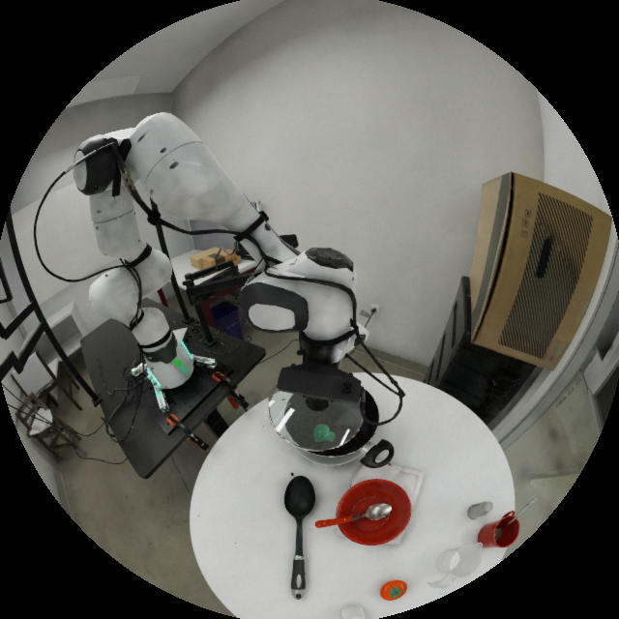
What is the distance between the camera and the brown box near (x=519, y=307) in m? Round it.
0.39

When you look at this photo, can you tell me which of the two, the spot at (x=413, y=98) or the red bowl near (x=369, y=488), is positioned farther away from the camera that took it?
spot at (x=413, y=98)

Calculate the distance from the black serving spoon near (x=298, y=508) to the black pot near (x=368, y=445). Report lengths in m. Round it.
0.24

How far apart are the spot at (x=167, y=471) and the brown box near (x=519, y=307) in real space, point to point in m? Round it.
1.91

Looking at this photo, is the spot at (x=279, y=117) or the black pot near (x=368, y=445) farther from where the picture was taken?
spot at (x=279, y=117)

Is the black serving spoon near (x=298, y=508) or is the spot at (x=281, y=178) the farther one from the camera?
spot at (x=281, y=178)

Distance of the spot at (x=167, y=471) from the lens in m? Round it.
0.93

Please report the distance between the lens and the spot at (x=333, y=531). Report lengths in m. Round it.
0.31

